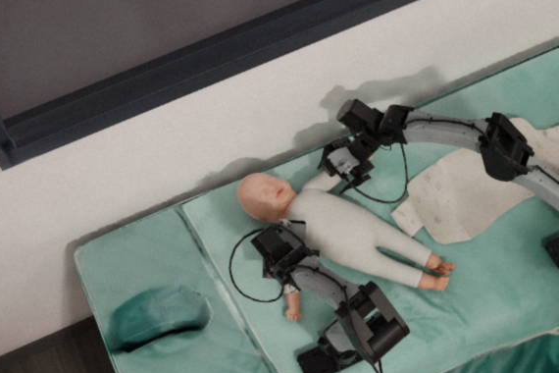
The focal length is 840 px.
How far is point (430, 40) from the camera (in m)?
2.019
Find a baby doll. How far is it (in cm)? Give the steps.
Location: (348, 222)
Edges: (255, 172), (448, 282)
Apparent size = √((448 − 255)² + (282 − 172)²) = 222 px
Actual size ≈ 51.3 cm
Distance from the camera = focal length × actual size / apparent size = 840 × 51.3 / 222 = 194.1 cm
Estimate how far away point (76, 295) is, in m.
2.432
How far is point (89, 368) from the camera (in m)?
2.629
